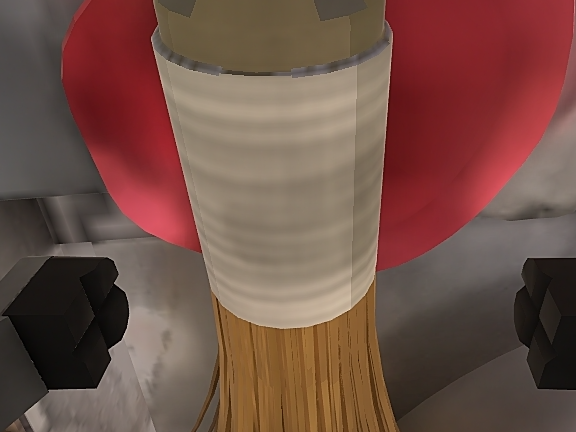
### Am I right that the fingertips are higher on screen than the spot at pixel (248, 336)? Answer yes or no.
Yes.

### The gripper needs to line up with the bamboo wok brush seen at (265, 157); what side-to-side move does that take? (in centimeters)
That's 1.1 cm to the left.

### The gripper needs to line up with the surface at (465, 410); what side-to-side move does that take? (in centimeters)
That's 6.8 cm to the right.

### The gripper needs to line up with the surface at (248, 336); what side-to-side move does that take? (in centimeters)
That's 2.3 cm to the left.

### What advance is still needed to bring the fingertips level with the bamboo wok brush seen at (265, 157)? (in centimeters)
That'd be 1.3 cm.

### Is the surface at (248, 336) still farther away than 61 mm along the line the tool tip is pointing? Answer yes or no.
no

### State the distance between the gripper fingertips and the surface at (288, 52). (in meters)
approx 0.042 m

